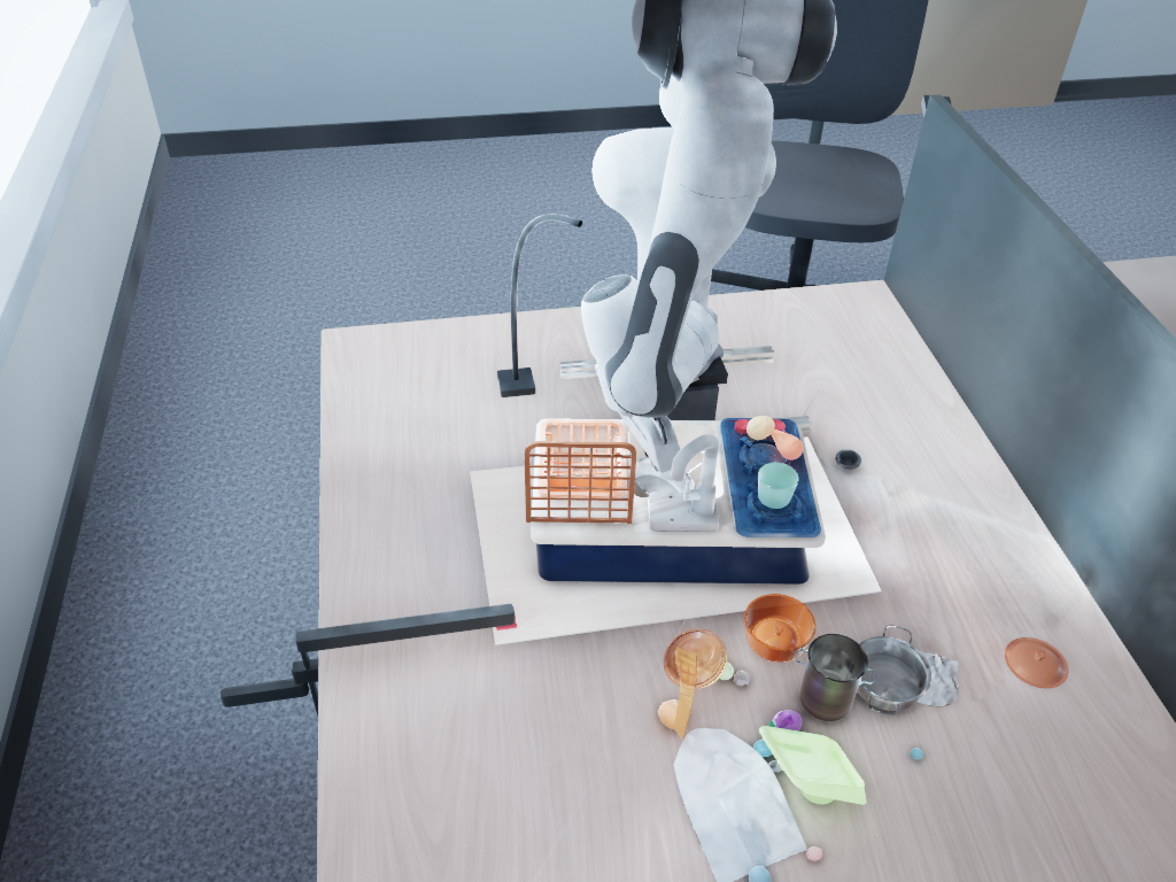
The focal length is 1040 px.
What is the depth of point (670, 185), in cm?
115.3
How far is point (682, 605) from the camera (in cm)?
143.1
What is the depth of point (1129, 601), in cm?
138.5
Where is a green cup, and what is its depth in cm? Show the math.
Position in the image: (771, 489)
Edge pixels: (778, 463), (778, 508)
Size in the image = 508 - 463 = 45 px
Actual size ≈ 6.3 cm
Depth = focal length · actual size / size in the image = 1040 · 6.3 / 45 = 145.6 cm
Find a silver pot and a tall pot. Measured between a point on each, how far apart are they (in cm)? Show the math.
Silver pot: pixel (906, 688), depth ≈ 133.8 cm
Tall pot: pixel (836, 687), depth ≈ 124.8 cm
Offset across the image ≈ 11.4 cm
Depth offset = 133.8 - 124.8 = 9.0 cm
Distance = √(offset across the image² + depth offset²) = √(11.4² + 9.0²) = 14.5 cm
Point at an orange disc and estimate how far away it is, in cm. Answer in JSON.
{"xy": [1045, 663], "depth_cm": 136.1}
